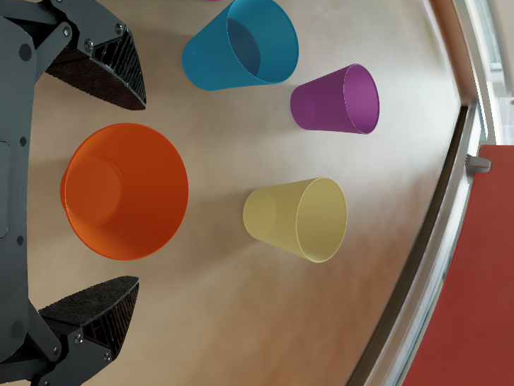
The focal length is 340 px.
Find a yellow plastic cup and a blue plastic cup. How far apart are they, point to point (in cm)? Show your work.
Yellow plastic cup: at (299, 218), depth ~ 36.8 cm
Blue plastic cup: at (219, 59), depth ~ 23.5 cm
Gap across the image ~ 14.0 cm
Depth gap = 36.8 - 23.5 = 13.3 cm
Distance = sqrt(gap across the image**2 + depth gap**2) = sqrt(14.0**2 + 13.3**2) = 19.3 cm
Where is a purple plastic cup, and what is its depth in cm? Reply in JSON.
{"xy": [357, 103], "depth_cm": 38.1}
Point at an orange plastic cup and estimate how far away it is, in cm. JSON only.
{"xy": [114, 203], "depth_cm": 25.6}
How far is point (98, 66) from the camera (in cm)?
11.3
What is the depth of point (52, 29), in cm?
8.3
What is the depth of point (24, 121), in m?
0.065
